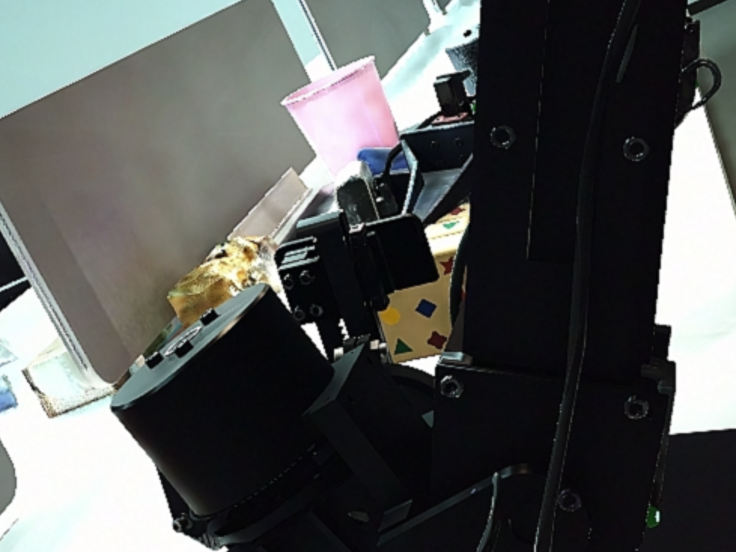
Could you check which is nearer to the camera, the spot at pixel column 491, row 468 or the spot at pixel column 166, row 78? -> The spot at pixel column 491, row 468
From this vantage point, how far off is the spot at pixel column 148, row 411? -> 13.6 in
Which of the spot at pixel column 398, row 537 and the spot at pixel column 259, row 101 is at the front, depth-wise? -> The spot at pixel column 398, row 537
